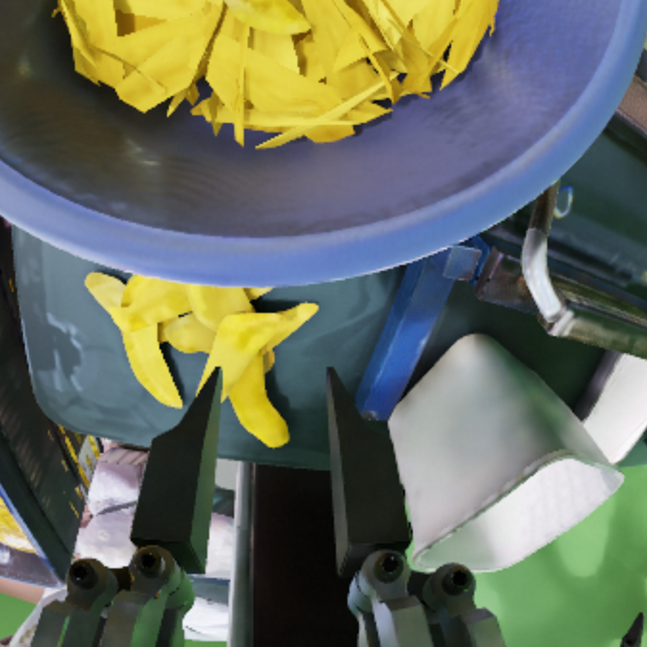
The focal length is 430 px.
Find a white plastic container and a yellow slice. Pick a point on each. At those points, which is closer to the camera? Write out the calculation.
White plastic container: at (532, 465), depth ≈ 19.2 cm
Yellow slice: at (239, 352), depth ≈ 28.1 cm
Depths: 19.2 < 28.1
Answer: white plastic container
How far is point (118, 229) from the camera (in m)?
0.11
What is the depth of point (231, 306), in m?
0.27
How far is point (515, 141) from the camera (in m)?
0.12
